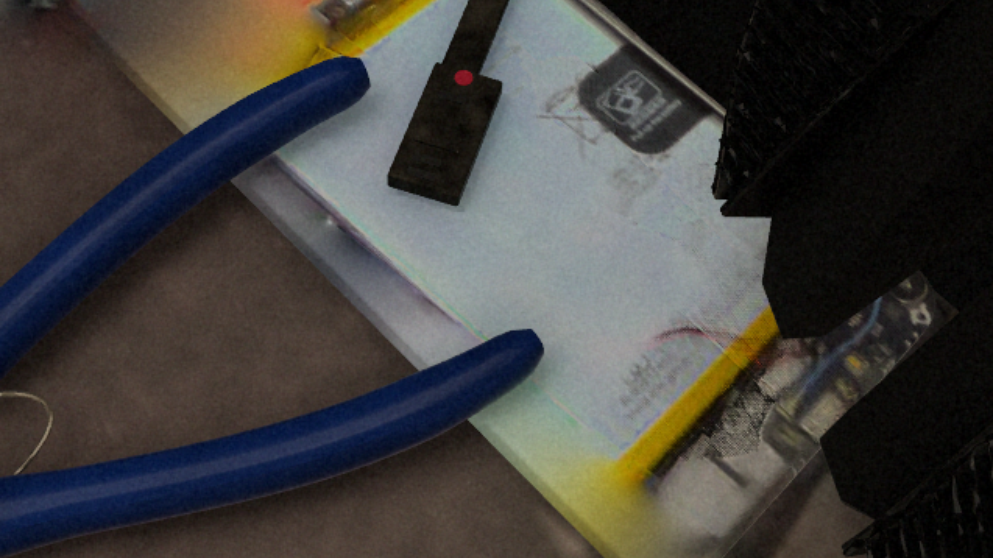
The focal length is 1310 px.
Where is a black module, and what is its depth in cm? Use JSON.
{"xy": [451, 100], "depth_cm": 23.3}
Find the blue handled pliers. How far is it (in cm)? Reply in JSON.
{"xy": [432, 398], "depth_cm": 19.7}
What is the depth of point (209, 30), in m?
0.242
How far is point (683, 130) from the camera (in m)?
0.243
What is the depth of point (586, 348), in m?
0.216
